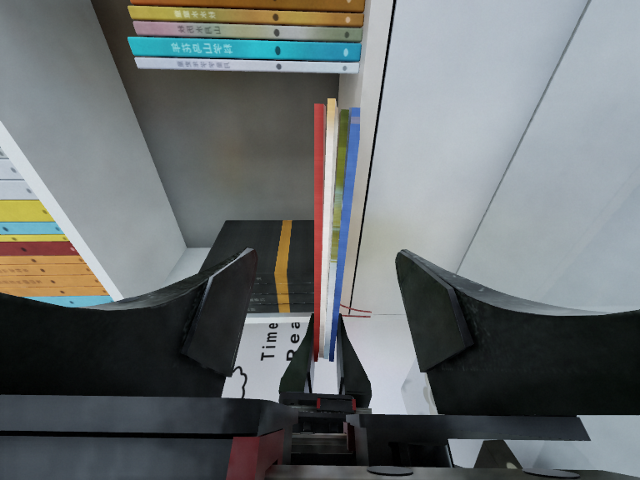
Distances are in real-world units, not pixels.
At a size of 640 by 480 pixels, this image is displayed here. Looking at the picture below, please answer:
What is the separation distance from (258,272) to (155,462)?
1.196 feet

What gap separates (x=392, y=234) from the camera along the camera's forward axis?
1.136 feet

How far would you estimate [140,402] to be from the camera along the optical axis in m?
0.025

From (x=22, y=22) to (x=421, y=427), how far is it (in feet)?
1.634

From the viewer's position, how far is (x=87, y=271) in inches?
14.85

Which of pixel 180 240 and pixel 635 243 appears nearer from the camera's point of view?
pixel 635 243

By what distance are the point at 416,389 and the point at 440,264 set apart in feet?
1.144

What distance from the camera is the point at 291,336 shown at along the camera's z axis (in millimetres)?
1663

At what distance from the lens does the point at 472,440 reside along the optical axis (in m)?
0.361

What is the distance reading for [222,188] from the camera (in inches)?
20.52

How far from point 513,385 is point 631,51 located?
284 mm

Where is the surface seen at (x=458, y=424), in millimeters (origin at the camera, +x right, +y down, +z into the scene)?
(37, 49, 64)

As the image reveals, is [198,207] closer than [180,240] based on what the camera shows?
Yes

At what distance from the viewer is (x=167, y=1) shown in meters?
0.216

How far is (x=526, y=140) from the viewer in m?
0.268

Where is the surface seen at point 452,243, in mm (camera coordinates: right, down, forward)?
(201, 6, 361)

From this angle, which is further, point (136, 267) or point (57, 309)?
point (136, 267)

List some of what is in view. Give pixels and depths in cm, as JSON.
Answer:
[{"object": "thin book", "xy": [338, 175], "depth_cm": 15.9}, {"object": "shelf book", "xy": [296, 297], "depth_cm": 41.2}, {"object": "red storybook", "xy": [318, 181], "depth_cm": 15.9}]
